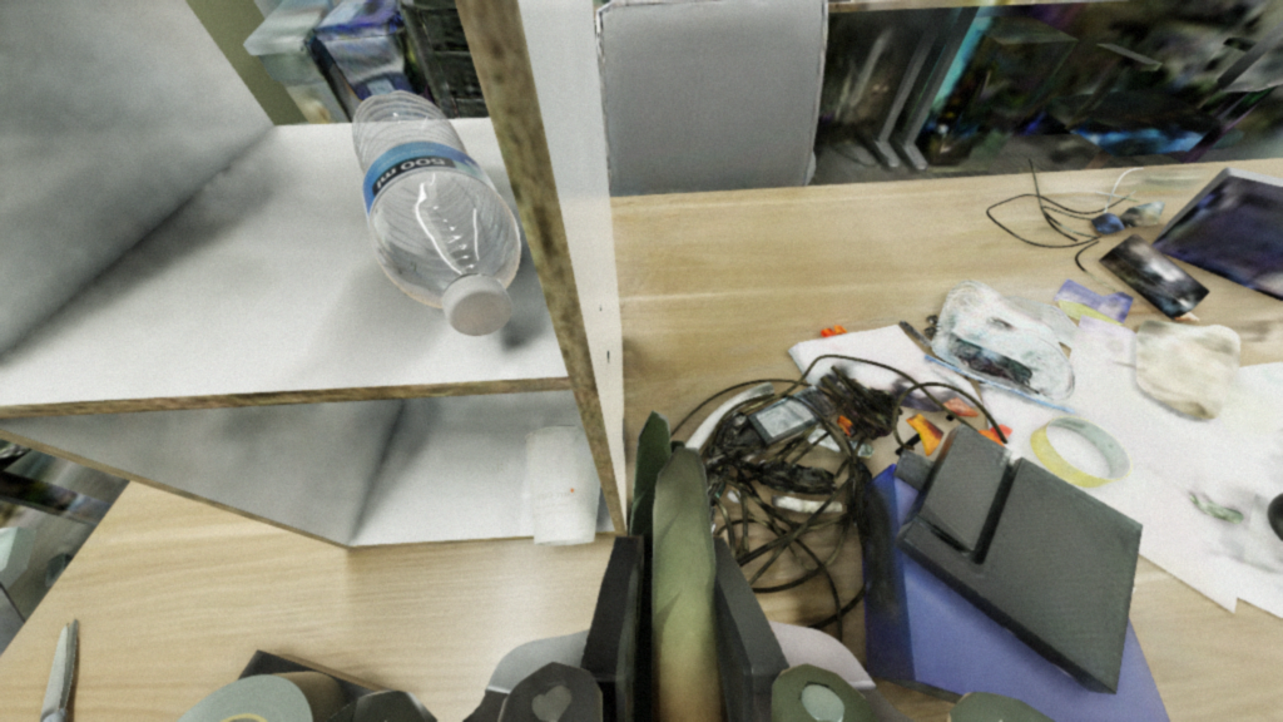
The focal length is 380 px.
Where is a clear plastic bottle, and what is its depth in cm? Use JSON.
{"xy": [432, 198], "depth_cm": 16.0}
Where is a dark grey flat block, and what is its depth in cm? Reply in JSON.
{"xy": [1076, 570], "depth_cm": 31.4}
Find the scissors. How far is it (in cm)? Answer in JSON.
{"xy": [62, 692], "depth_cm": 35.5}
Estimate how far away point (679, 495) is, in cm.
7.9
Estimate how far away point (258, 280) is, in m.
0.225
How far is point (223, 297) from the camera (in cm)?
21.7
